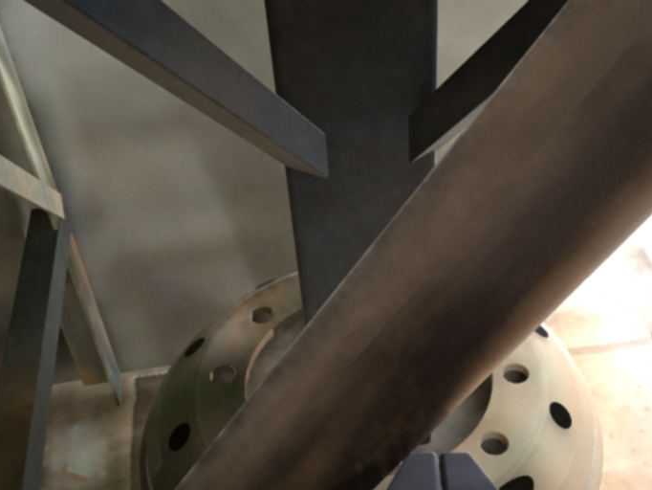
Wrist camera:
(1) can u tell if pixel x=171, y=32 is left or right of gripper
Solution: Left
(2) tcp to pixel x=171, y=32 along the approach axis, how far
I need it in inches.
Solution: 13.9 inches
